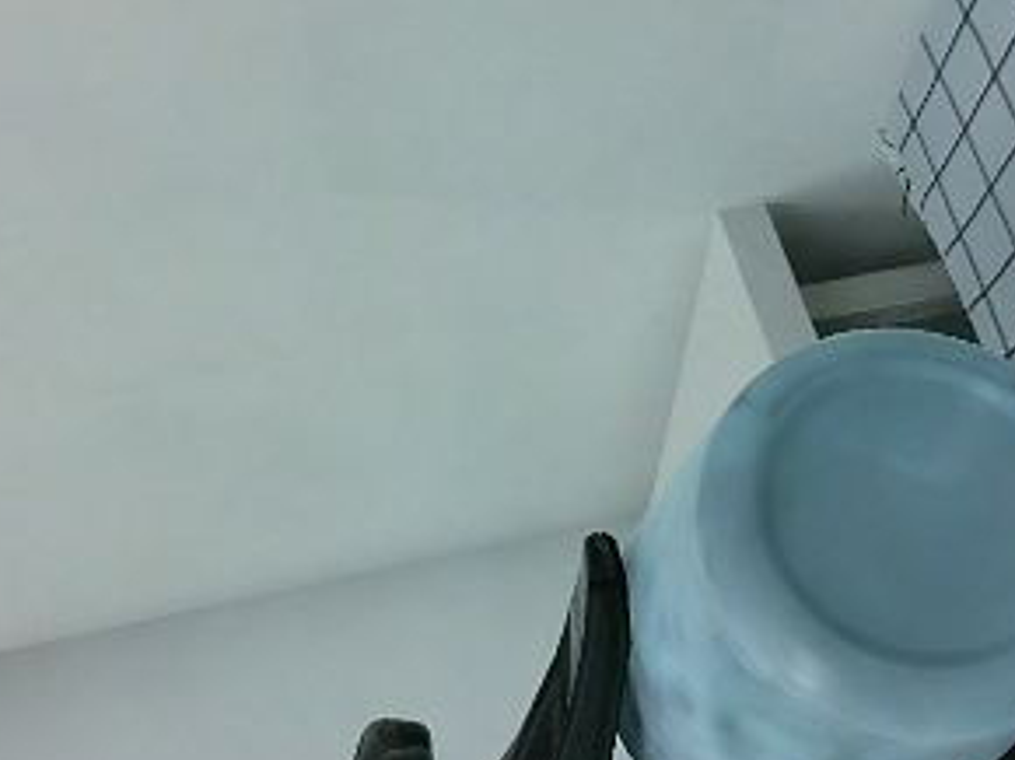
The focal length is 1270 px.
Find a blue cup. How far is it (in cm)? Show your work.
Position in the image: (838, 586)
Edge pixels: (702, 438), (1010, 747)
Size in the image = √((1010 - 702)² + (747 - 438)²) = 436 px
Actual size ≈ 5.8 cm
Distance from the camera = focal length × actual size / size in the image = 1270 × 5.8 / 436 = 16.9 cm
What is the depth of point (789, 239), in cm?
92.1
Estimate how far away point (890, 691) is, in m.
0.158
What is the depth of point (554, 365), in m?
1.018
